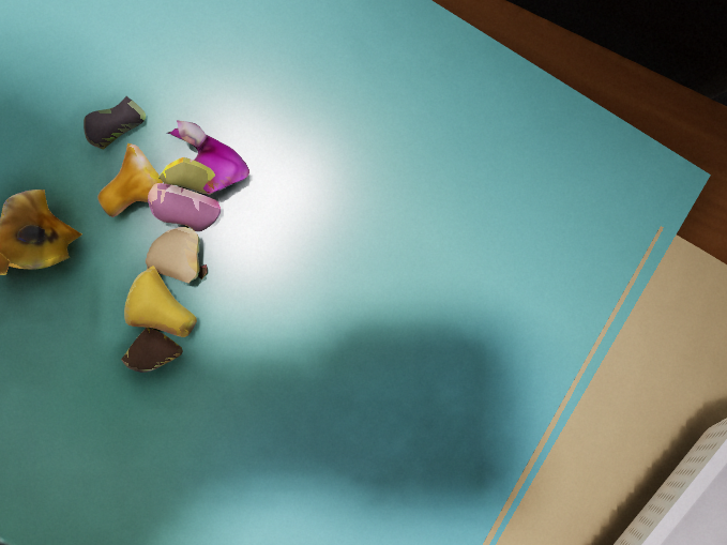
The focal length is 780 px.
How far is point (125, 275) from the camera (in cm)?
23.7
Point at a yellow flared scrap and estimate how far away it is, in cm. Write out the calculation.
Pixel: (169, 318)
Edge pixels: (132, 284), (173, 335)
Size in the image = √((173 - 132)² + (335 - 284)²) = 65 px
Physical size ≈ 1.9 cm
Distance = focal length · physical size / size in the image = 780 · 1.9 / 65 = 22.8 cm
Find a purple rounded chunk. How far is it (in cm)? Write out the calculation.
Pixel: (182, 212)
Edge pixels: (162, 182), (220, 211)
Size in the image = √((220 - 162)² + (211 - 182)²) = 65 px
Physical size ≈ 1.9 cm
Distance = focal length · physical size / size in the image = 780 · 1.9 / 65 = 22.8 cm
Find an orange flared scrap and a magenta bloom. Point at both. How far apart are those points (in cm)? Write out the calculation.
Orange flared scrap: at (130, 191), depth ≈ 22.5 cm
Magenta bloom: at (214, 157), depth ≈ 22.4 cm
Offset in the image plane ≈ 2.6 cm
Depth offset = 22.5 - 22.4 = 0.1 cm
Distance = √(offset in the image plane² + depth offset²) = √(2.6² + 0.1²) = 2.6 cm
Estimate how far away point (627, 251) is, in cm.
22.5
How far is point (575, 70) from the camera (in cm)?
22.9
